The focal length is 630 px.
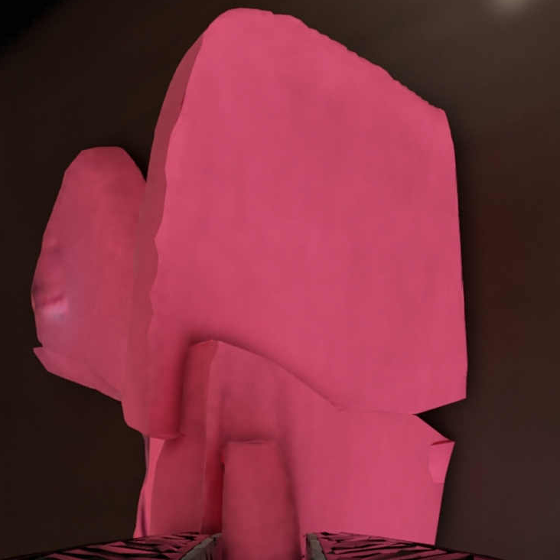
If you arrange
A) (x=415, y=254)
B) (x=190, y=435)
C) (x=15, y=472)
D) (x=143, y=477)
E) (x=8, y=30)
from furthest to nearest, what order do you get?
1. (x=8, y=30)
2. (x=15, y=472)
3. (x=143, y=477)
4. (x=415, y=254)
5. (x=190, y=435)

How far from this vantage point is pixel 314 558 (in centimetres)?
7.1

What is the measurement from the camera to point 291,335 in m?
0.120

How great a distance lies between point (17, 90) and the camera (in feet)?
1.179

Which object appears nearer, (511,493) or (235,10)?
(235,10)

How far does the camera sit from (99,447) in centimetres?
27.3

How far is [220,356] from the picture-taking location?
0.096m

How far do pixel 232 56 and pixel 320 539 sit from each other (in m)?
0.081

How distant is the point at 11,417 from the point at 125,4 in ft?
0.685

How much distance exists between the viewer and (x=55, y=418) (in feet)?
0.977

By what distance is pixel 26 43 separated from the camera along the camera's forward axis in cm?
35.9

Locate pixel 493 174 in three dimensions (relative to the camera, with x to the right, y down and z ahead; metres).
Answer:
(0.059, -0.029, 0.172)

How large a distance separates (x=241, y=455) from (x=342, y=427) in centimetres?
3.9

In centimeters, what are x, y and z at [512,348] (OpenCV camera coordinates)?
(6.1, 1.8, 16.4)

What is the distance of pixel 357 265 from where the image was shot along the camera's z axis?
13.5 centimetres

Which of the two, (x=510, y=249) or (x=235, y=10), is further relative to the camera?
(x=510, y=249)

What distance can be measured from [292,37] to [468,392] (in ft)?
0.337
